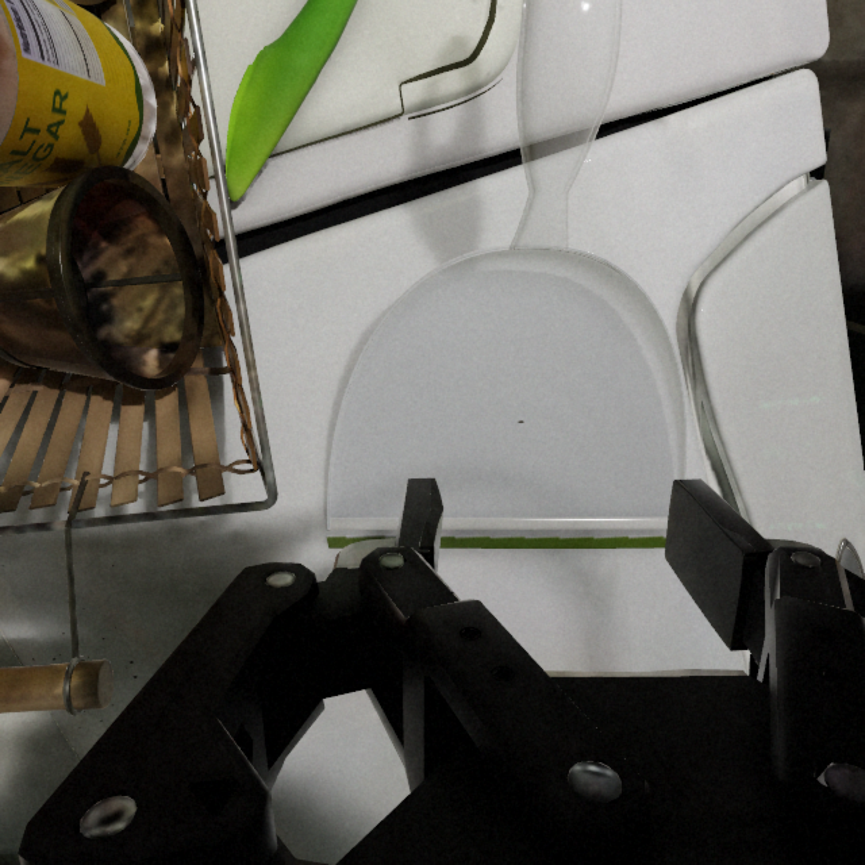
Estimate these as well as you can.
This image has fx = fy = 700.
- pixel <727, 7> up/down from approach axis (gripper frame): Up: 16.0 centimeters
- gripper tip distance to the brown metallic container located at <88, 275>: 25.3 centimeters
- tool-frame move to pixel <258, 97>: Left: 10.5 centimeters, up: 11.2 centimeters, forward: 18.5 centimeters
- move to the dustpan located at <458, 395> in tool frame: Left: 1.4 centimeters, down: 3.0 centimeters, forward: 20.4 centimeters
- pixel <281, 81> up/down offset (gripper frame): Up: 11.8 centimeters
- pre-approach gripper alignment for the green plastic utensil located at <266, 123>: Left: 10.2 centimeters, up: 10.2 centimeters
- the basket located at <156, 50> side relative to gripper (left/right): Left
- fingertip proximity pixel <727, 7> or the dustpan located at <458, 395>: The dustpan
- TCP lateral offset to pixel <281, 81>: Left: 9.4 centimeters
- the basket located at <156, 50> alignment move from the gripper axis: Left: 14.6 centimeters, up: 13.0 centimeters
